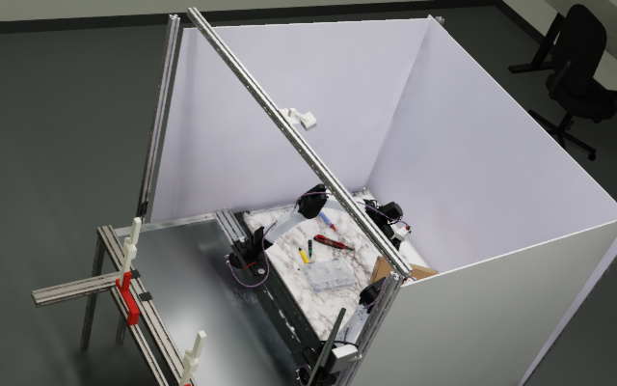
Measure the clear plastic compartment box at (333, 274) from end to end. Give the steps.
Physical span ≈ 20.8 cm
Opposite edges: (305, 279), (351, 271)
Span in the image = √((351 − 305)² + (279 − 271)²) = 47 px
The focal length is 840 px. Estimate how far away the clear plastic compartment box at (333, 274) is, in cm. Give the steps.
Distance = focal length × physical span / span in the image = 840 × 20.8 / 47 = 371.7 cm
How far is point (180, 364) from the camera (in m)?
3.043
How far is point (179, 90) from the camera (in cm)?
313.3
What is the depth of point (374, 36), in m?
3.466
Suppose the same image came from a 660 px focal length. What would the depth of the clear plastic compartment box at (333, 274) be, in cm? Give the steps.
Distance = focal length × physical span / span in the image = 660 × 20.8 / 47 = 292.1 cm
